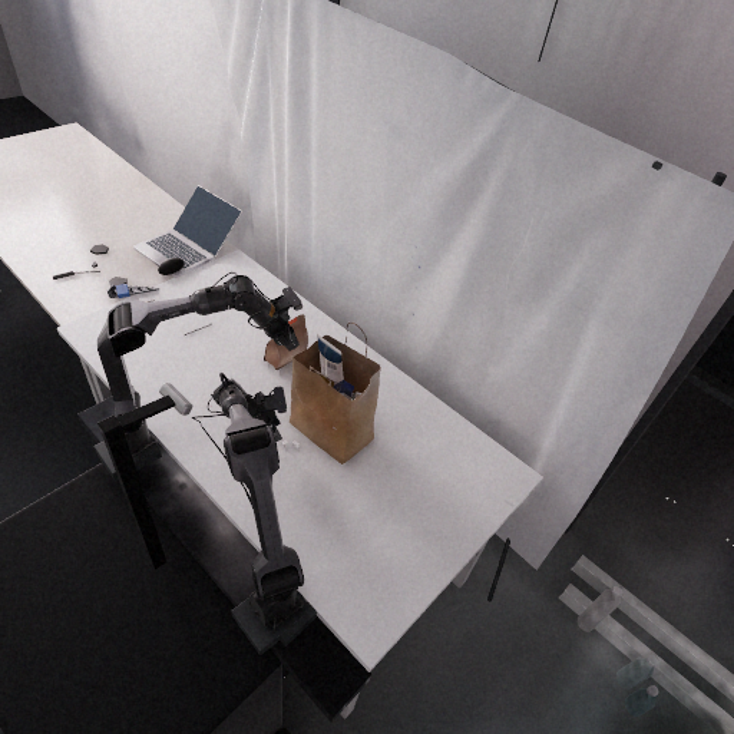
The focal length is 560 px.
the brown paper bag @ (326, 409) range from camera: 1.46 m
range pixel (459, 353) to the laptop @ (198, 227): 1.12 m
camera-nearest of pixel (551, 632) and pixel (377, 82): pixel (377, 82)
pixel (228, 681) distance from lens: 1.20 m
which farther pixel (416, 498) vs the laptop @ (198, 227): the laptop @ (198, 227)
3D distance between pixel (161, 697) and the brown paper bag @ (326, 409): 0.72 m
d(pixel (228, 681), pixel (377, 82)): 1.48 m
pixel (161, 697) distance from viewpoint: 1.17 m
